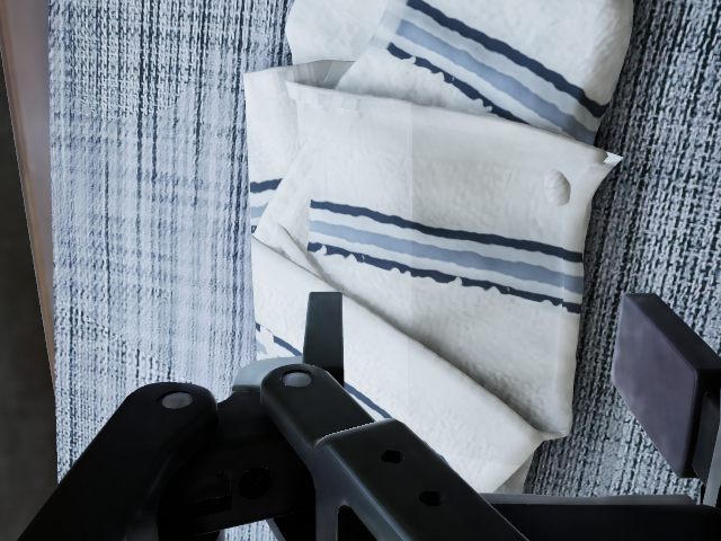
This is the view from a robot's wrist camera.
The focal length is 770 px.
Does pixel (152, 273) appear closer to the camera than pixel (0, 378) in this picture? Answer yes or no. Answer: Yes
Estimate the distance between the camera and pixel (229, 513). Answer: Roughly 118 mm from the viewpoint.
Which has the lower depth value, pixel (651, 72) or pixel (163, 108)? Answer: pixel (651, 72)
